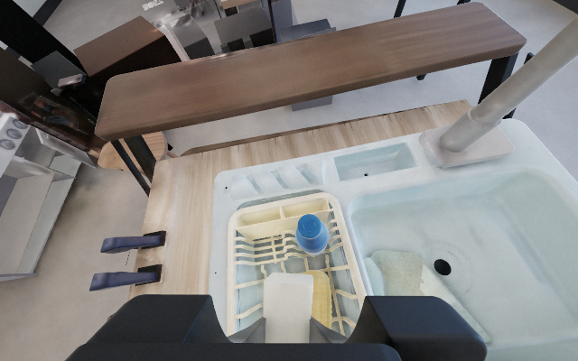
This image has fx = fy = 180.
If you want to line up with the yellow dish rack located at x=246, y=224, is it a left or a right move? left
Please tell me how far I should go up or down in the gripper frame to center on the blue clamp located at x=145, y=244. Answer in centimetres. down by 2.7 centimetres
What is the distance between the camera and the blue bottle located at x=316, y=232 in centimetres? approximately 12.7 centimetres
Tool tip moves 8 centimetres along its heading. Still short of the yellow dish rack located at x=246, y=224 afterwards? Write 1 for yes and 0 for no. 1
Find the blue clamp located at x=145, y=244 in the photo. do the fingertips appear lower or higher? lower
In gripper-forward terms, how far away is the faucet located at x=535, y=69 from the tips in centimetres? approximately 4.0 centimetres
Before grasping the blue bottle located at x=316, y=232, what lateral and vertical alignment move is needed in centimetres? right by 2.1 centimetres and up by 6.6 centimetres
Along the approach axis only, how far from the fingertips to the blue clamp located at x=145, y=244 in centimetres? approximately 14.0 centimetres
